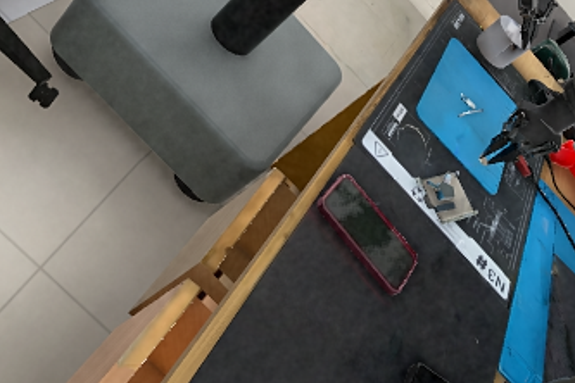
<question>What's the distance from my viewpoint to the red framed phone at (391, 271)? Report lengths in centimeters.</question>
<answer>About 85.5 centimetres.</answer>
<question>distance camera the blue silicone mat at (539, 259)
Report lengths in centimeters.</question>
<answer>Somewhere near 114.1 centimetres.</answer>
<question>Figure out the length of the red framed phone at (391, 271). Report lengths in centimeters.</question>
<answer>around 15.3 centimetres</answer>
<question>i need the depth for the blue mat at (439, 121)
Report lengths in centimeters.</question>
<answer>Looks like 114.3 centimetres.</answer>
